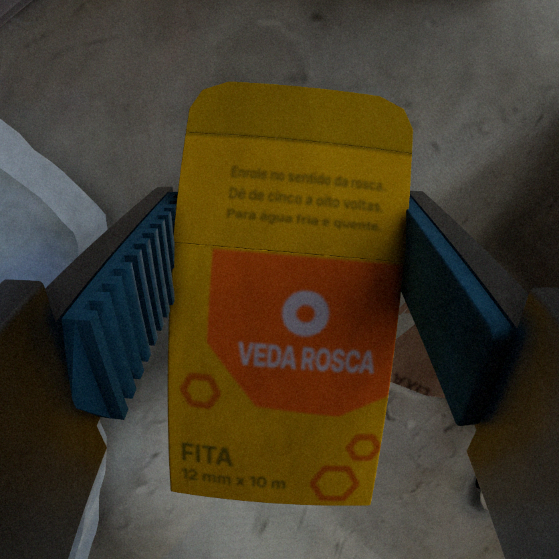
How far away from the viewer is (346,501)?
0.077 m

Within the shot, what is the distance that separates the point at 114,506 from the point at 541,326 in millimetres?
178

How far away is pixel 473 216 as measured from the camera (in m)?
0.197

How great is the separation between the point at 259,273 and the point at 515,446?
51mm

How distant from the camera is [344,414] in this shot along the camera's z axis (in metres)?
0.075

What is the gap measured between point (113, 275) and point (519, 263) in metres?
0.275

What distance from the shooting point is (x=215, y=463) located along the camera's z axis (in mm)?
77

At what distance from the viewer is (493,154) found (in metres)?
0.144

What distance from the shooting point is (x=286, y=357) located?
2.94 inches

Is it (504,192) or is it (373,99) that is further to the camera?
(504,192)

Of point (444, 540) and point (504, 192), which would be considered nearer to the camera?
point (504, 192)

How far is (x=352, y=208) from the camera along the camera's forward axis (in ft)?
0.238

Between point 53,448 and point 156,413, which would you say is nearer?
point 53,448

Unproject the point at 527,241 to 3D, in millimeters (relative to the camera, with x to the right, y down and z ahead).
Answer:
(167, -25, 237)

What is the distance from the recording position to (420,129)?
0.134 metres

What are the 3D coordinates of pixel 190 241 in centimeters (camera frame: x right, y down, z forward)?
(-1.7, -0.7, 7.3)

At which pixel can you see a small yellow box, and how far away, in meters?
(293, 216), 0.073 meters

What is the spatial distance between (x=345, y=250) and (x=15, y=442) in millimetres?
60
